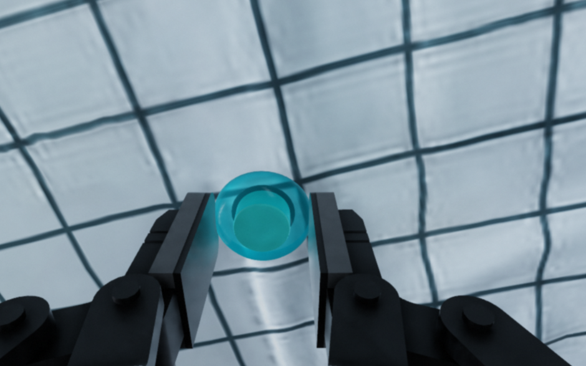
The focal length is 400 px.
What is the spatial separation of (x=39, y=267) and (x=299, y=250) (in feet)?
0.367

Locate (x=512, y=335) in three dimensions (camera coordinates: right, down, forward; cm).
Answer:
(3.6, 2.5, 6.6)

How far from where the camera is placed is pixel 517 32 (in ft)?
0.416

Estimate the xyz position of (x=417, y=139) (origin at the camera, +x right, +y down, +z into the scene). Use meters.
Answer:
(0.045, -0.016, 0.145)

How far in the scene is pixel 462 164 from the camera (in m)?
0.148

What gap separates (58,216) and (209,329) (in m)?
0.083

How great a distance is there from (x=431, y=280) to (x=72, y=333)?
0.145 metres

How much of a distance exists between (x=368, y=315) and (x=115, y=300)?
4.5 centimetres

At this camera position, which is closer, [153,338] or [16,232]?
[153,338]

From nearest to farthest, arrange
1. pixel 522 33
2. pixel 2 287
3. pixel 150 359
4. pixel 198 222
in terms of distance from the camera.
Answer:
pixel 150 359 < pixel 198 222 < pixel 522 33 < pixel 2 287

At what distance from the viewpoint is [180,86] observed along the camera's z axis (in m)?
0.134

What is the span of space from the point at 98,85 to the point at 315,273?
0.097m

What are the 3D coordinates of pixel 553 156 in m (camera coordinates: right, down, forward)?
(0.096, -0.010, 0.147)

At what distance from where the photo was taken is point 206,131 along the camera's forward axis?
5.60 inches

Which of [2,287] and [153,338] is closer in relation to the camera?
[153,338]

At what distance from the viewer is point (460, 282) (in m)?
0.175

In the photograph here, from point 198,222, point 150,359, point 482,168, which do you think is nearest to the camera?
point 150,359

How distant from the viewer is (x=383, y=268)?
0.171 m

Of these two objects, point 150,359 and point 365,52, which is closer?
point 150,359

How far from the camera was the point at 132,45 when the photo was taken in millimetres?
128

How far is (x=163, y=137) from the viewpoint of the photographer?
0.467 feet

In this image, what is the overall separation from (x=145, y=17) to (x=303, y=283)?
12.1 centimetres

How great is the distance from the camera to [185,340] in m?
0.089
